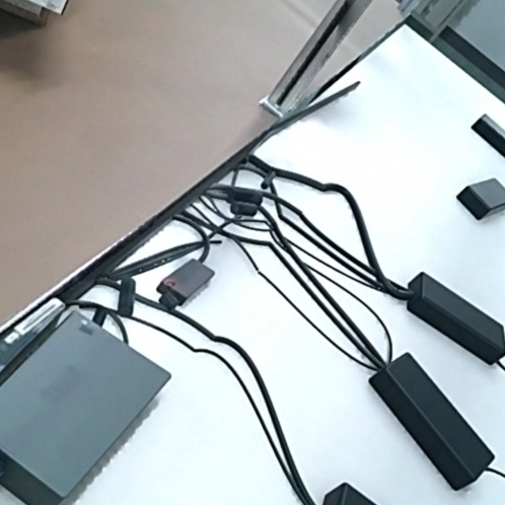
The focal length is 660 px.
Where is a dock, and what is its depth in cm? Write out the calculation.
Location: (83, 384)
Endpoints: (16, 368), (108, 449)
Size in the image = √((108 - 16)² + (449 - 368)²) = 123 px
Actual size ≈ 9.9 cm
Depth = focal length × actual size / size in the image = 660 × 9.9 / 123 = 53.1 cm
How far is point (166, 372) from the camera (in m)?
0.608
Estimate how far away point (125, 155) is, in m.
0.813
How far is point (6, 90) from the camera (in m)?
0.778
